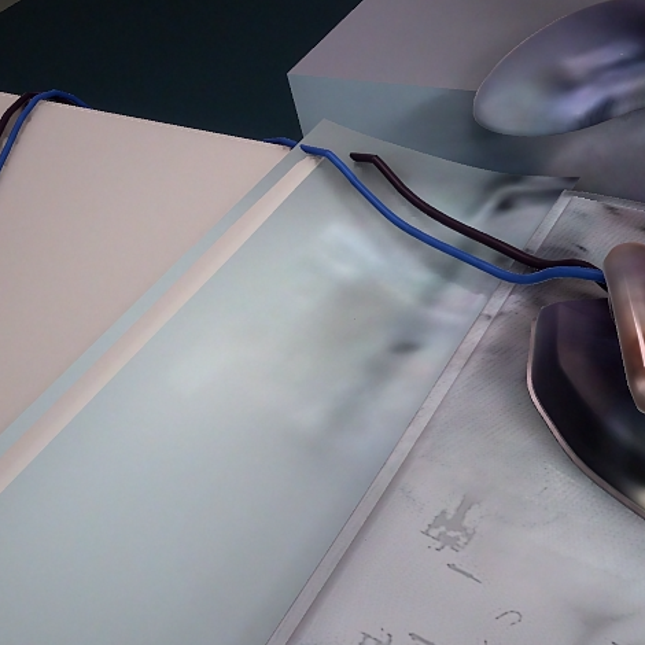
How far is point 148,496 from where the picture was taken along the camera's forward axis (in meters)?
0.662

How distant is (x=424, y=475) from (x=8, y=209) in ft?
2.260

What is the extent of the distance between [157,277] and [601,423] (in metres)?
0.490

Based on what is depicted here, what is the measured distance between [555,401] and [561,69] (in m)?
0.458

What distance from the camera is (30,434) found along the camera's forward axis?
2.299 feet

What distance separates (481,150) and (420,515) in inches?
22.84

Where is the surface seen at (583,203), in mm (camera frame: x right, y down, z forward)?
(256, -116, 749)

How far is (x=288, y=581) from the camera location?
56.4 centimetres

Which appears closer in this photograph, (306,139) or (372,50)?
(306,139)

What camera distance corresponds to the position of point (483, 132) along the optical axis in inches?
37.87

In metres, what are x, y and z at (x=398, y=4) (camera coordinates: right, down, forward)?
(0.113, -0.473, 1.143)

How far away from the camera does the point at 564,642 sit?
0.464 m

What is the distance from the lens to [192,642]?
556 millimetres

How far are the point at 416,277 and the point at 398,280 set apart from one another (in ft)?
0.061

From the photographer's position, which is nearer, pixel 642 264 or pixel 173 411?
pixel 642 264

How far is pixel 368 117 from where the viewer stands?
104.1 centimetres

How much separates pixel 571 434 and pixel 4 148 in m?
0.893

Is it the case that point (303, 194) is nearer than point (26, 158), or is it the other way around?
point (303, 194)

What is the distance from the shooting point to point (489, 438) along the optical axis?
0.579 m

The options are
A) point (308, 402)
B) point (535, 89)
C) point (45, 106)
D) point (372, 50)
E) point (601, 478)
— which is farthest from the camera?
point (45, 106)

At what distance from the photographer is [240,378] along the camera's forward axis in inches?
29.01

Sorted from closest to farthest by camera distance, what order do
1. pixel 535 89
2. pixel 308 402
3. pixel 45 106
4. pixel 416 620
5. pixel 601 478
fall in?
pixel 416 620 < pixel 601 478 < pixel 308 402 < pixel 535 89 < pixel 45 106

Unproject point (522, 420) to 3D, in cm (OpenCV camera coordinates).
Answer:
(15.2, 7.5, 58.4)
